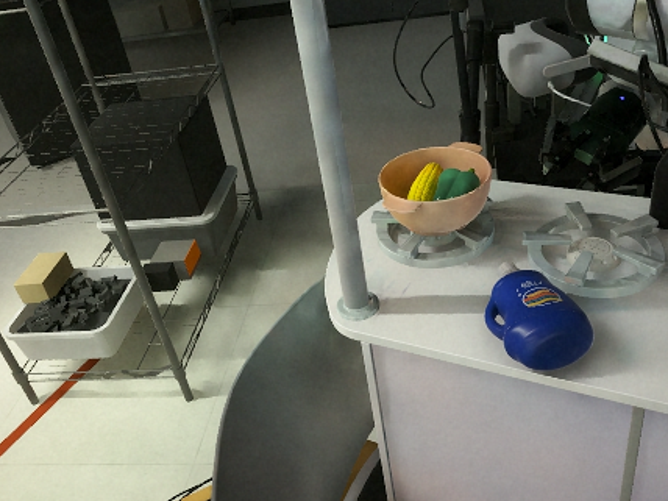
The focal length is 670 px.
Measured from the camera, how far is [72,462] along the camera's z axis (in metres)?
1.74

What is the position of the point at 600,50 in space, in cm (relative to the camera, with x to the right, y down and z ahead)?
(34.0, -25.5, 85.2)

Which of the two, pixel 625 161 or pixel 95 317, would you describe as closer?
pixel 625 161

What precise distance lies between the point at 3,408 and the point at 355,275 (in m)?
1.68

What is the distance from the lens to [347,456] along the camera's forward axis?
88.2 centimetres

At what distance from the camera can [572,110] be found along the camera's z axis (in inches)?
45.74

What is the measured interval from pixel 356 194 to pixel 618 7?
5.842 ft

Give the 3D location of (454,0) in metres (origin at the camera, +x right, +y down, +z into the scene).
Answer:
(0.164, -0.339, 0.910)

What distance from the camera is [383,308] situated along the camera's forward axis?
0.67 meters

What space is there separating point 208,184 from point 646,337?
68.95 inches

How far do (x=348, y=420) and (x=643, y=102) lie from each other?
53.3cm

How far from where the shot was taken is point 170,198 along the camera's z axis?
208.6cm

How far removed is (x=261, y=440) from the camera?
0.74 m

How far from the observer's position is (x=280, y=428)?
0.77m

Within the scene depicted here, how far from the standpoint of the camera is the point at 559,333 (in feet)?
1.78

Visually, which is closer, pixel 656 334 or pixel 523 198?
pixel 656 334
